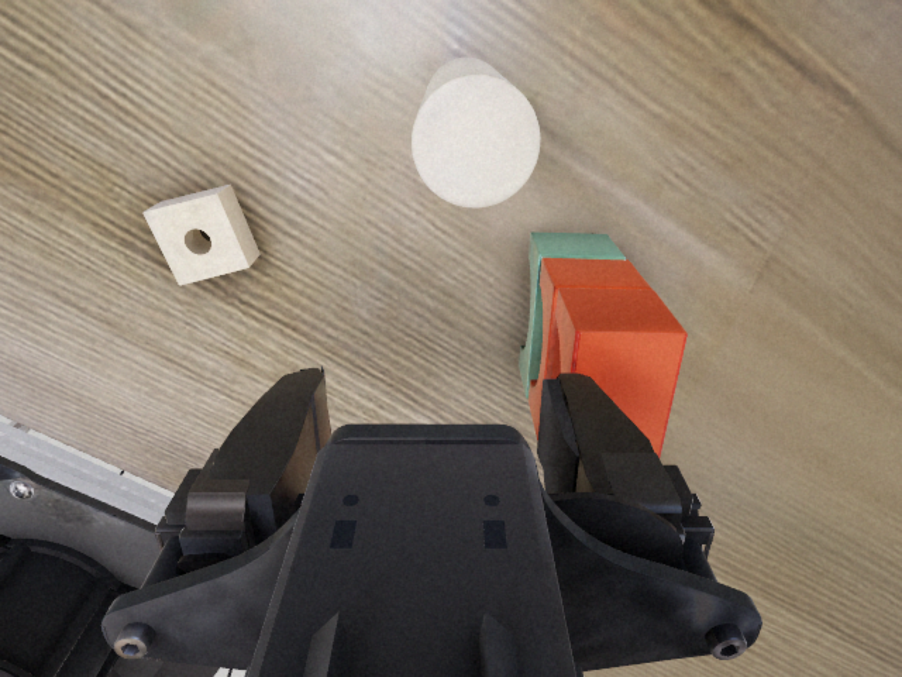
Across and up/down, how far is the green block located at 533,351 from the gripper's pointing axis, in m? Shift 0.035 m to the right and 0.025 m down.
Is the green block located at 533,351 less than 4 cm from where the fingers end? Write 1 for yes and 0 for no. 0
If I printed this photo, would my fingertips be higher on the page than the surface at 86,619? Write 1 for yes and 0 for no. 1.
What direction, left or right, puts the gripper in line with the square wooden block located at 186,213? Going by the photo, left.
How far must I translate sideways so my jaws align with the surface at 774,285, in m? 0.135 m to the right, more or less.
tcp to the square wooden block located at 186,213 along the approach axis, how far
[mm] About 88 mm.
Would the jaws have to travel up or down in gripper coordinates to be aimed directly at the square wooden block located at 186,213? Move the gripper up.
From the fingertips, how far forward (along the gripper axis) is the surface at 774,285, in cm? 10.4 cm.
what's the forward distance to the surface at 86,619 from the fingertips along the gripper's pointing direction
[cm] 7.5 cm in the pointing direction.
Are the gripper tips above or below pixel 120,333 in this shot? In the shot, the gripper tips are below pixel 120,333.
